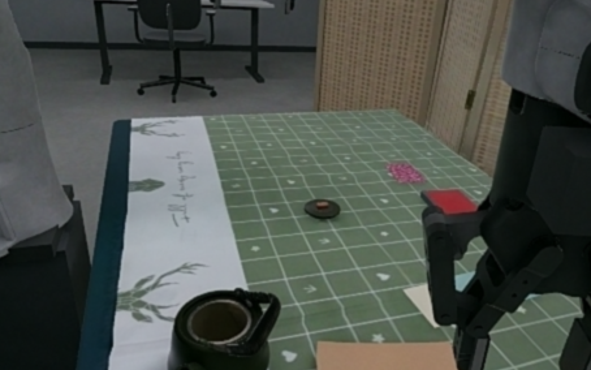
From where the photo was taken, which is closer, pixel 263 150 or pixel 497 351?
pixel 497 351

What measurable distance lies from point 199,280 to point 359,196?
0.329m

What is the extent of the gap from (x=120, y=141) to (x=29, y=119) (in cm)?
38.6

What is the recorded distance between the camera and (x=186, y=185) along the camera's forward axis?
78.7cm

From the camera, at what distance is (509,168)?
0.193 metres

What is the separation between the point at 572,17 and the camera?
0.460 ft

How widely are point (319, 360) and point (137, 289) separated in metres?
0.236

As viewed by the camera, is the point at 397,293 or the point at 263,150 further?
the point at 263,150

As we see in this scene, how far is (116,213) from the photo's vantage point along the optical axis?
0.698 meters

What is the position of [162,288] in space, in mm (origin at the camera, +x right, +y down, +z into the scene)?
(-153, 120, 546)

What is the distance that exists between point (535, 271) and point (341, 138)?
84.4 cm

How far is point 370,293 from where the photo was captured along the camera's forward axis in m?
0.547

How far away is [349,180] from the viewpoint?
834 mm

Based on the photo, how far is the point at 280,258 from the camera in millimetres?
606

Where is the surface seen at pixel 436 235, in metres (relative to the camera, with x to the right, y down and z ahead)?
(0.067, 0.024, 0.210)

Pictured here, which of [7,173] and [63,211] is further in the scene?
[63,211]

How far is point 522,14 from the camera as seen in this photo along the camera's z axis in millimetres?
167
